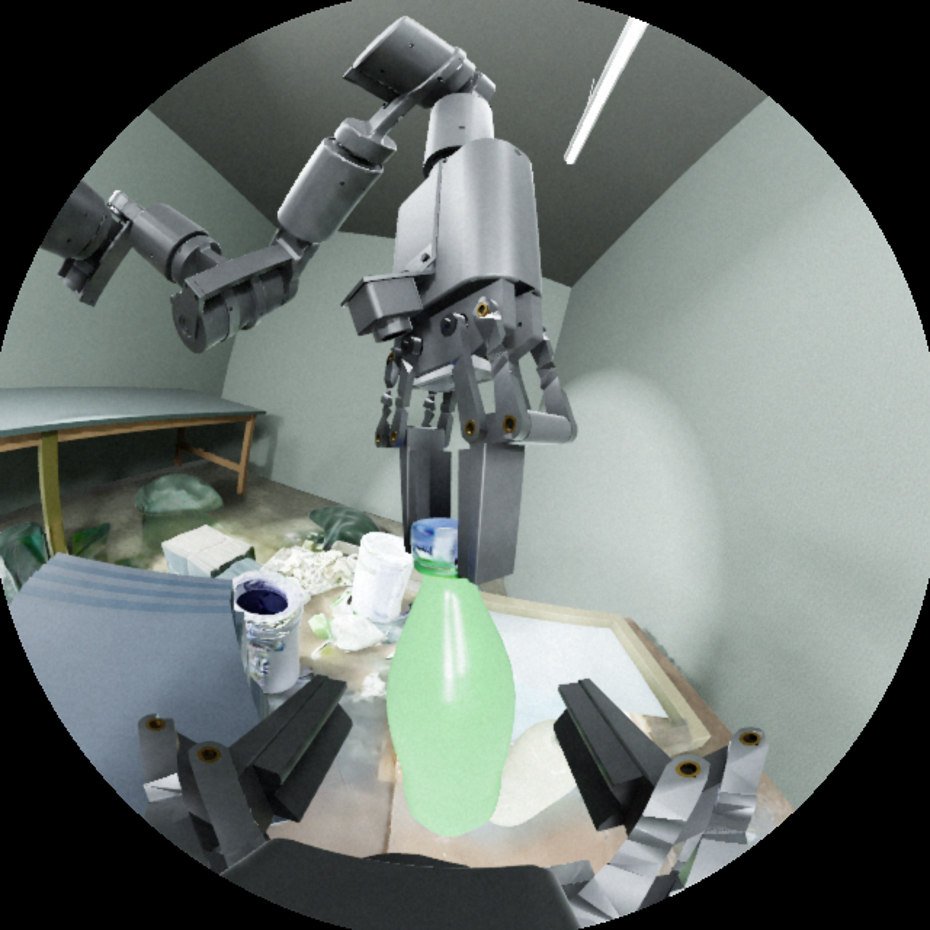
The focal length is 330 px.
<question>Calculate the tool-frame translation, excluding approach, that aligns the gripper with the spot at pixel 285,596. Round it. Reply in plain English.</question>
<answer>The in-plane displacement from the gripper axis to the spot at pixel 285,596 amounts to 24 centimetres left and 5 centimetres down.</answer>
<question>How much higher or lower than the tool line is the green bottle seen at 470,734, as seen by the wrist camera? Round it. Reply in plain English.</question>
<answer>About 4 centimetres down.</answer>
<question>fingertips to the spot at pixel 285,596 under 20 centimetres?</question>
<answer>no</answer>
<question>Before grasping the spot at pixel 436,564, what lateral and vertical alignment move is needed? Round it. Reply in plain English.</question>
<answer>It needs 1 centimetre to the left and 5 centimetres up.</answer>
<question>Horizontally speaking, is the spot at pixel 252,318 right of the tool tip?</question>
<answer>no</answer>
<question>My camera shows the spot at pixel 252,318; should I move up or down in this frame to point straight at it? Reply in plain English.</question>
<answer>It has to go up to point at the spot at pixel 252,318.</answer>
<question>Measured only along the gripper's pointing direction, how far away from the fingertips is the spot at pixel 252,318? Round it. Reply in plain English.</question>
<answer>It's 12 centimetres.</answer>
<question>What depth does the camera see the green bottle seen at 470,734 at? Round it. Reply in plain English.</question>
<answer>Estimated at 12 centimetres.</answer>
